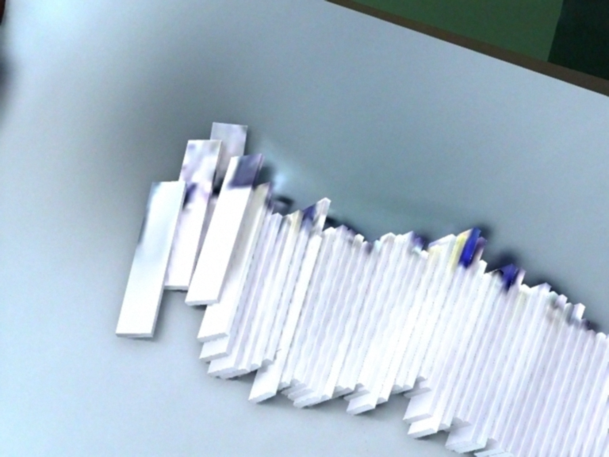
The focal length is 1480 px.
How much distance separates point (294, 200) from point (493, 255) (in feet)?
0.32

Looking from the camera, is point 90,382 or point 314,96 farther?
point 314,96

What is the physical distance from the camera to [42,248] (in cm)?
67.8

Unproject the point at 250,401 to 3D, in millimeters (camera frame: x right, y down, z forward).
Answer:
(-23, 74, 636)

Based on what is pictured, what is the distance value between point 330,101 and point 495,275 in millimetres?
132

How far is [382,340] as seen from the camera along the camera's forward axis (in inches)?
25.19

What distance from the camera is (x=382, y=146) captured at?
71.7 centimetres

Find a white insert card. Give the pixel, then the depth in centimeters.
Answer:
[144, 320], 65.1 centimeters

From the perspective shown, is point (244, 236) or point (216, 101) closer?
point (244, 236)

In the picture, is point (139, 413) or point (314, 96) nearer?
point (139, 413)

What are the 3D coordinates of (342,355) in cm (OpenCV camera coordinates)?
(1.6, 5.5, 63.5)

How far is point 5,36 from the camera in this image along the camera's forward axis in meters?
0.75

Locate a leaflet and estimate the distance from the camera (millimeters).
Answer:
(246, 320), 644 millimeters

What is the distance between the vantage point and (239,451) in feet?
2.05

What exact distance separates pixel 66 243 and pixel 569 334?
23.2 centimetres

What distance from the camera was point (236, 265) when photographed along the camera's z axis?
660 mm

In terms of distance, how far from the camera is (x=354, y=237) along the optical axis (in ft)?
2.20

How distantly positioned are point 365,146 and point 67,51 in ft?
0.52

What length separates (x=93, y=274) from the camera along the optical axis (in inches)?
26.44
